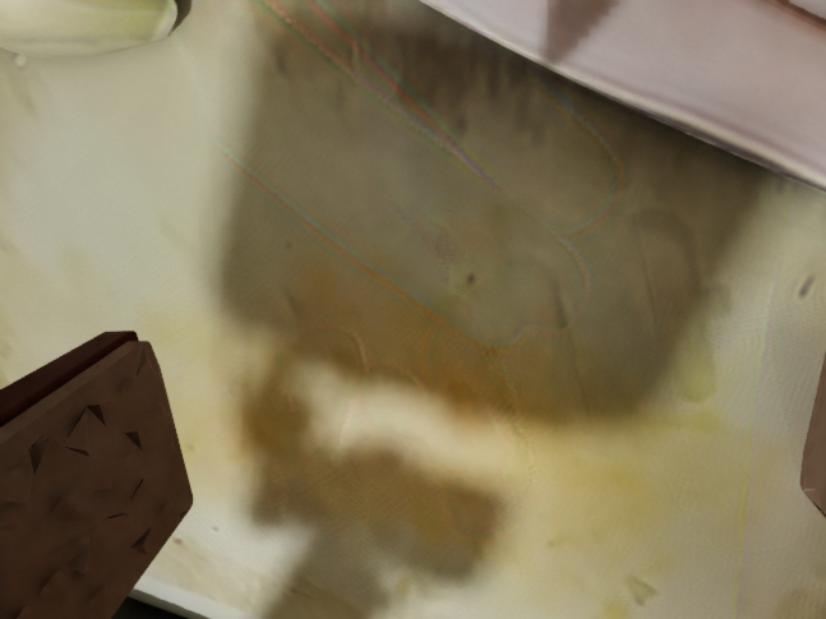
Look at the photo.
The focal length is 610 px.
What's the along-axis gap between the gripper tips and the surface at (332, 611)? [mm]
113
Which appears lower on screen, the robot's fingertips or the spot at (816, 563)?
the spot at (816, 563)
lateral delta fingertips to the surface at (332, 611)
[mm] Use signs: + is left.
+60
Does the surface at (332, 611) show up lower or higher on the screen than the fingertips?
lower
